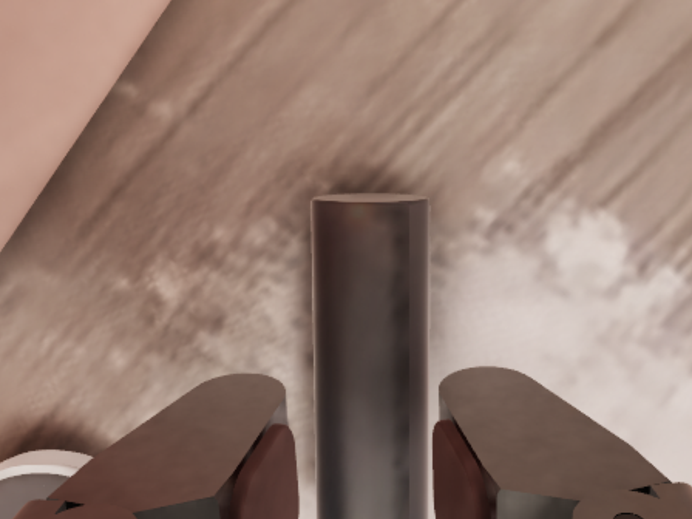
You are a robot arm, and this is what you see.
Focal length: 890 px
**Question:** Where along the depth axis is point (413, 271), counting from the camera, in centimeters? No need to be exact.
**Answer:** 22

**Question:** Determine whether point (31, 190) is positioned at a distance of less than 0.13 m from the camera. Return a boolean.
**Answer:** false

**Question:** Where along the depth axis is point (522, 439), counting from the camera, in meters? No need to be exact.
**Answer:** 0.16

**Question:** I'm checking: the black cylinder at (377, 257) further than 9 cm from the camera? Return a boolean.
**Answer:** true

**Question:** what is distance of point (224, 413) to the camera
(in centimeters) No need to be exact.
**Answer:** 18

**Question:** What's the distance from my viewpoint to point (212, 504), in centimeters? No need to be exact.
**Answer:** 15

